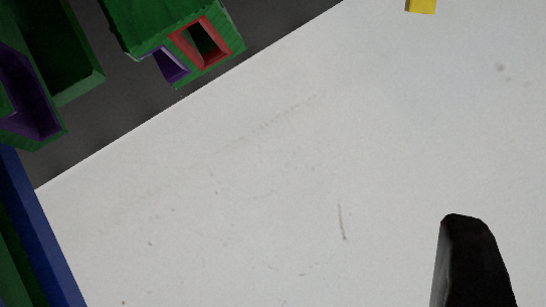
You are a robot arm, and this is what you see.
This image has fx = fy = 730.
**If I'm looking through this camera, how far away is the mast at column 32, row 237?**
7.9 in

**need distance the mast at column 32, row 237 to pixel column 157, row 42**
2.7 in

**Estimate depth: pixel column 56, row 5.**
8.9 in

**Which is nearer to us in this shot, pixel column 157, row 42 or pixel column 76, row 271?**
pixel column 157, row 42

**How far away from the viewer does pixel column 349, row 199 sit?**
19.7 in

